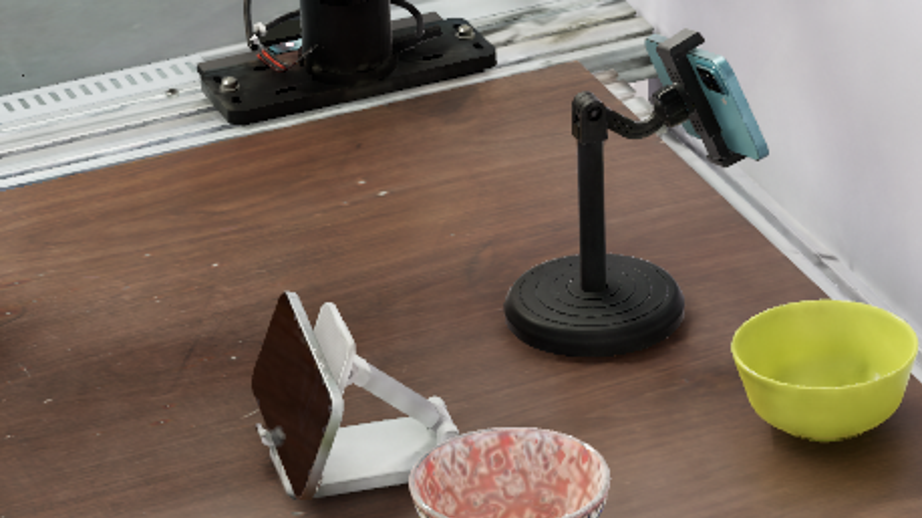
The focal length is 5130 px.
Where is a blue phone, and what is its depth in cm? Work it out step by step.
Position in the image: (737, 111)
Opposite edges: (704, 50), (753, 158)
Size in the image = sqrt((753 - 704)**2 + (158 - 50)**2) = 119 px
Real size ~ 7.4 cm
Distance from the camera = focal length * real size / size in the image = 5130 * 7.4 / 119 = 319.0 cm
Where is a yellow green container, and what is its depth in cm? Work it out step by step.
Position in the image: (852, 394)
Opposite edges: (739, 370), (911, 370)
Size in the image = 911 - 739 = 172 px
Real size ~ 10.4 cm
Distance from the camera = focal length * real size / size in the image = 5130 * 10.4 / 172 = 310.2 cm
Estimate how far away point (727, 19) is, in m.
3.506
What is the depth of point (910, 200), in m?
3.299
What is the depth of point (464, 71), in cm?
356.4
